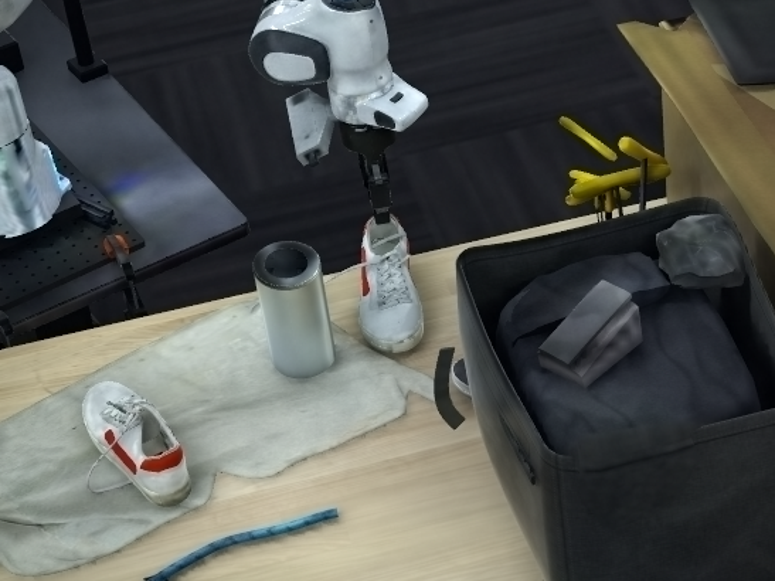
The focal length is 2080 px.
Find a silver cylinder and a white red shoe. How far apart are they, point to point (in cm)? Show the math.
Silver cylinder: pixel (292, 349), depth ≈ 268.8 cm
White red shoe: pixel (383, 296), depth ≈ 278.2 cm
Difference in the image plane ≈ 13.2 cm
Depth difference = 278.2 − 268.8 = 9.4 cm
Straight-line distance = √(difference in the image plane² + depth difference²) = √(13.2² + 9.4²) = 16.2 cm
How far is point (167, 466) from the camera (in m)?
2.517
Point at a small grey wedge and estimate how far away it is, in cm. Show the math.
Location: (600, 356)
Opposite edges: (555, 372), (640, 326)
Apparent size = √((640 − 555)² + (372 − 326)²) = 97 px
True size ≈ 10.7 cm
Depth = focal length × true size ÷ apparent size = 2080 × 10.7 ÷ 97 = 229.4 cm
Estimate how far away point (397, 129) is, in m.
2.704
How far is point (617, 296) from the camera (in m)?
2.233
